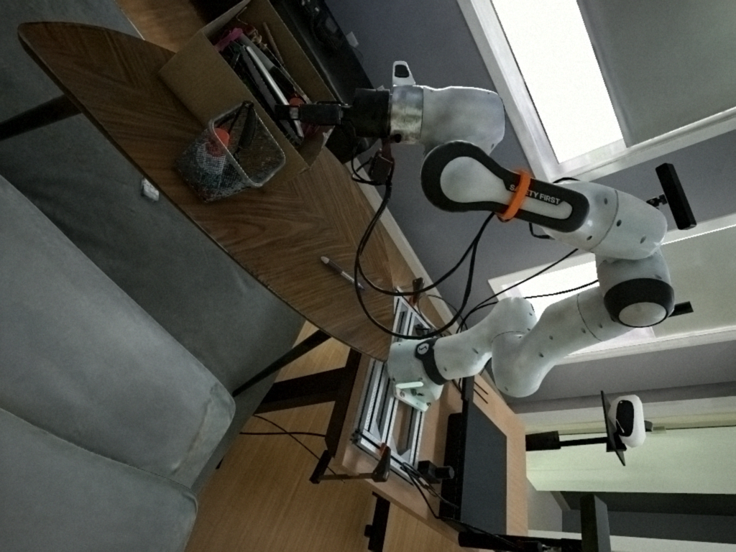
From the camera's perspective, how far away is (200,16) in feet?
6.778

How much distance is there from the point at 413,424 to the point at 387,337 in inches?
16.27

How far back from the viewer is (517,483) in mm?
1712

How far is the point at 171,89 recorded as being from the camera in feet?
2.093

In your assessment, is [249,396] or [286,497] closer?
[249,396]

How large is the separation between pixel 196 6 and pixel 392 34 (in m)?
0.955

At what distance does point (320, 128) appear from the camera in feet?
2.696

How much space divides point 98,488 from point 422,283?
1.005 metres

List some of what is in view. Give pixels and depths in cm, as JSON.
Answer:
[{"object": "sunglasses", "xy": [245, 134], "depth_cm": 61.6}]

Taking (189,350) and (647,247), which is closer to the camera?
(647,247)

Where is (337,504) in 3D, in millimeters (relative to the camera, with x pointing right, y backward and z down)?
(-138, -1962, 1037)

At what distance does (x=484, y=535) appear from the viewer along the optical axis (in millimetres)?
1178

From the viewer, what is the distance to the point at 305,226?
81.2 centimetres

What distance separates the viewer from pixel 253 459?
1.683 metres

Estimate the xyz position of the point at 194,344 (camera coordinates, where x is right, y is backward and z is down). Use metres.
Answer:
(-0.439, -1.096, 0.174)

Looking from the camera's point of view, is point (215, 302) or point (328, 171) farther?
point (215, 302)

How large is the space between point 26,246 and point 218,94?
16.68 inches

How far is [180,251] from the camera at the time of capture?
1.118 metres
